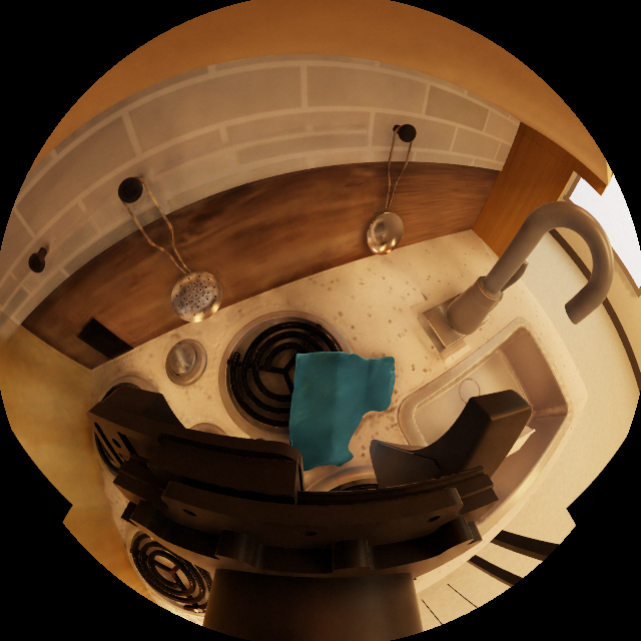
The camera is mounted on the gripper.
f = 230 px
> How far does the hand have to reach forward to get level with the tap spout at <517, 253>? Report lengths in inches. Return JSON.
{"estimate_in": 1.0}
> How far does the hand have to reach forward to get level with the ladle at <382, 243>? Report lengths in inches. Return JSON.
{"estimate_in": 6.2}
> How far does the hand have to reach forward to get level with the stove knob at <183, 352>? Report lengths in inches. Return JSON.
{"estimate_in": 3.1}
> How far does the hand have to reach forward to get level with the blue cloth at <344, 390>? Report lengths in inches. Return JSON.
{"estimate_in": 1.6}
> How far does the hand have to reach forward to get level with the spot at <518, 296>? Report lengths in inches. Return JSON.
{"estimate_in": 6.0}
